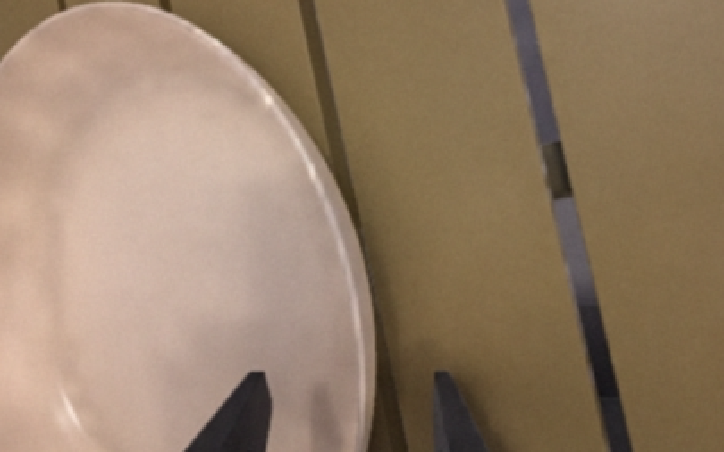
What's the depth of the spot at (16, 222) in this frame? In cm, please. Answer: 18.8 cm
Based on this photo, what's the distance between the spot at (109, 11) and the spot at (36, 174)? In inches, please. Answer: 3.6 in
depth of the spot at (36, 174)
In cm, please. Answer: 18.2 cm
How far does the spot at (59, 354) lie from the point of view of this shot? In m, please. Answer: 0.196 m
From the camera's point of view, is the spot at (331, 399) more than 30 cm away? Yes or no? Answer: No
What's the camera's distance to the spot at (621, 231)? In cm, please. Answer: 9.0 cm
